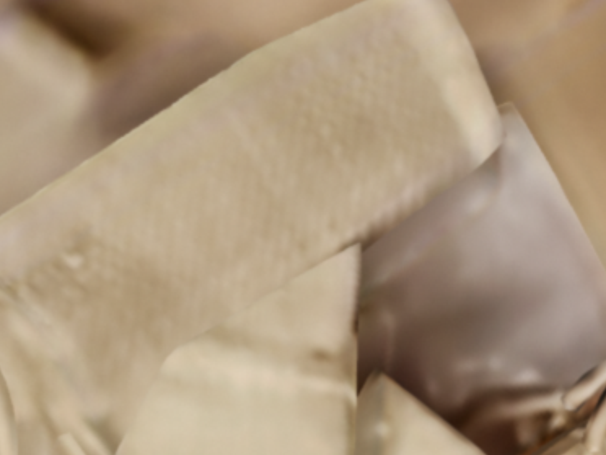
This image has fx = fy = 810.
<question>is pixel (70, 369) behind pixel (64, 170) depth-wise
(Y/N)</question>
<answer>N</answer>
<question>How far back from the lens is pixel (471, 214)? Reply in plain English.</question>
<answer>The camera sees pixel (471, 214) at a depth of 13.4 cm.</answer>
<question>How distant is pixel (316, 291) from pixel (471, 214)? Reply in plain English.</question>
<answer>The vector from pixel (471, 214) to pixel (316, 291) has a length of 3.4 cm.</answer>
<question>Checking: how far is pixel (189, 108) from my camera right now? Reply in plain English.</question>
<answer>In camera coordinates, pixel (189, 108) has a depth of 11.0 cm.</answer>
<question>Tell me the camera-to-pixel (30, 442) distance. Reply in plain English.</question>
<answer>In camera coordinates, pixel (30, 442) has a depth of 10.9 cm.</answer>
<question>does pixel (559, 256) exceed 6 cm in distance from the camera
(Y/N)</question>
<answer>Y</answer>
